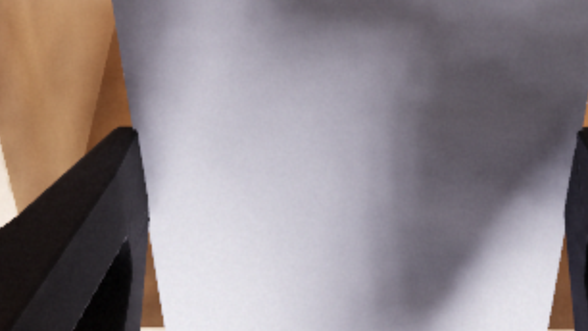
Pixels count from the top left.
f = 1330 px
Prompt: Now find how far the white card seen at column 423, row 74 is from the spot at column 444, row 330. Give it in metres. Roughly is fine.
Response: 0.05 m

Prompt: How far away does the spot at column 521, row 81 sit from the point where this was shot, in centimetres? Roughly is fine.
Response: 15 cm

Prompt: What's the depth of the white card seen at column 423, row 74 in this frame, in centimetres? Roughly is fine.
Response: 15 cm

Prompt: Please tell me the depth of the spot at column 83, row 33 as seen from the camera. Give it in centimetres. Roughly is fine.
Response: 24 cm

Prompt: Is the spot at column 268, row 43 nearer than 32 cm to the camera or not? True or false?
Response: True

